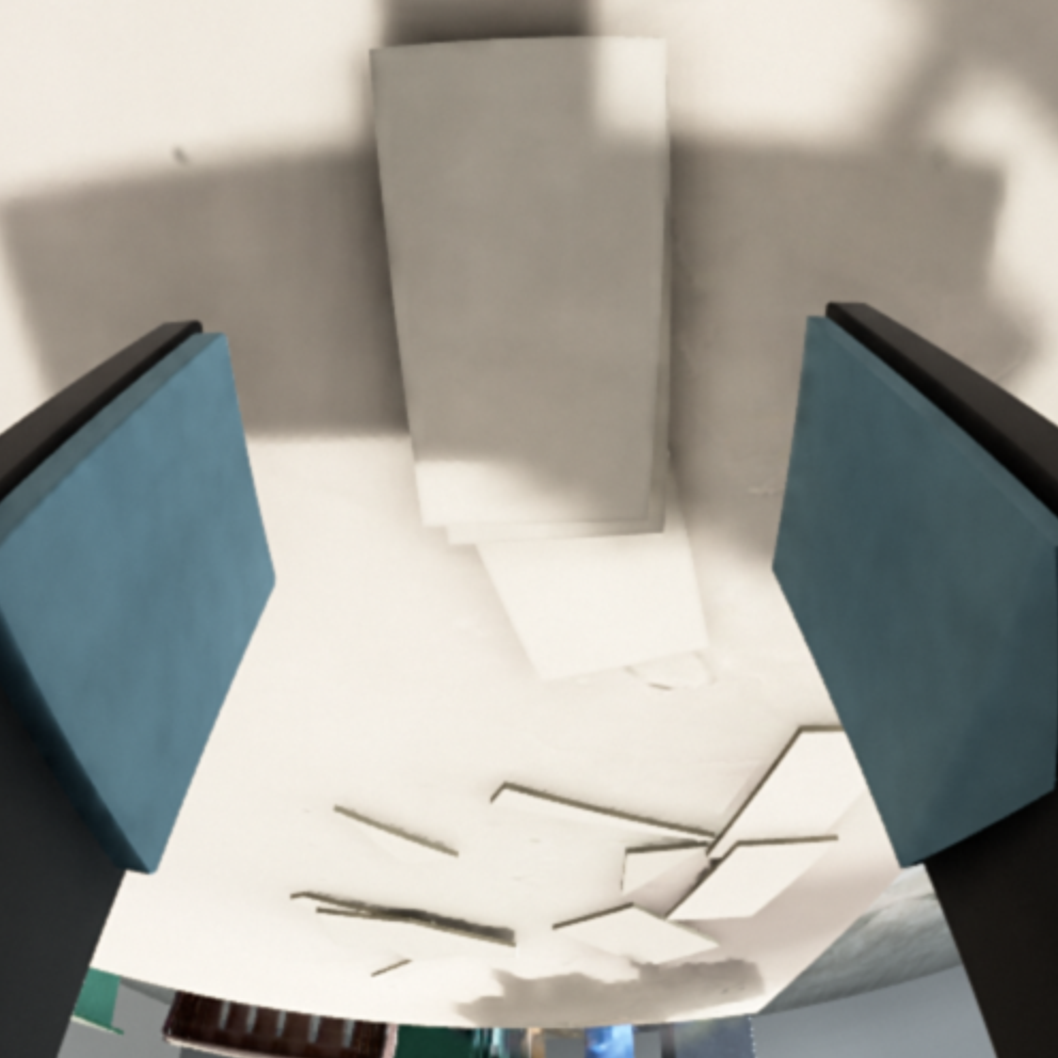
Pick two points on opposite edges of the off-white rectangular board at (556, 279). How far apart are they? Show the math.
Real size ~ 3.6 cm
Edge pixels: (392, 283), (661, 278)
Apparent size = sqrt((661 - 392)**2 + (283 - 278)**2) = 269 px
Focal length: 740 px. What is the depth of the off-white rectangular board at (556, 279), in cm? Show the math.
Depth = focal length * real size / apparent size = 740 * 3.6 / 269 = 9.9 cm
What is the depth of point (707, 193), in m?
0.096
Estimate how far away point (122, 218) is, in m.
0.097
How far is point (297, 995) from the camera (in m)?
0.318
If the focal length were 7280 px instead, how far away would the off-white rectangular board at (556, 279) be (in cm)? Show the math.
Depth = focal length * real size / apparent size = 7280 * 3.6 / 269 = 97.4 cm
